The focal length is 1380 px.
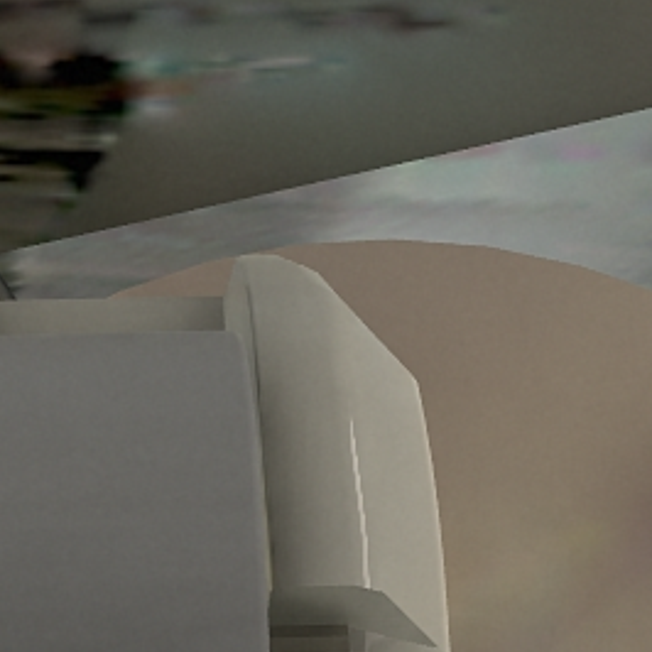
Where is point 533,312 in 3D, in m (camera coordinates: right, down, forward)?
(0.028, -0.002, 0.193)

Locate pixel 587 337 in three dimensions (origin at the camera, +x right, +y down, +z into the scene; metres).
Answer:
(0.035, 0.002, 0.192)

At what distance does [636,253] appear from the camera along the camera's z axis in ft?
1.176

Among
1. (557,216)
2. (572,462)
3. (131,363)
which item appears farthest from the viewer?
(557,216)

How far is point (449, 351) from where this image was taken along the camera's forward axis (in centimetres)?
18.9

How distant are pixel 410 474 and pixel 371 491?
0.010m

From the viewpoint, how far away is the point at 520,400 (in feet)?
0.609

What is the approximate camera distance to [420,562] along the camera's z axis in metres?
0.095

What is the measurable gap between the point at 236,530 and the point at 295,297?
3.1cm

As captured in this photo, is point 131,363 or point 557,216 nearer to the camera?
point 131,363

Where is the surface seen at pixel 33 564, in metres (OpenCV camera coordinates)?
(-0.015, 0.012, 0.069)

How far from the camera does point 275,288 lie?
0.101 meters

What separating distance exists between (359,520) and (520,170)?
291mm

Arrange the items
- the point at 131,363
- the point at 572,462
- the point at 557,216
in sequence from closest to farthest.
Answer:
the point at 131,363, the point at 572,462, the point at 557,216

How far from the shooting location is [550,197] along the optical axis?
0.365 metres

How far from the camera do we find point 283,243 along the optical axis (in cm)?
35.1

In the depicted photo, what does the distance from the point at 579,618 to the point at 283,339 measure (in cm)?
9.0

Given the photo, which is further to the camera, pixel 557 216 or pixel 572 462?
pixel 557 216

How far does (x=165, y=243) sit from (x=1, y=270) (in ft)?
0.137

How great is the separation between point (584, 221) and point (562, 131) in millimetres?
29

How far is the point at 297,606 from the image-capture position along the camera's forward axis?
0.281 feet

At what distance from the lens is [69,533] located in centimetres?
7.0
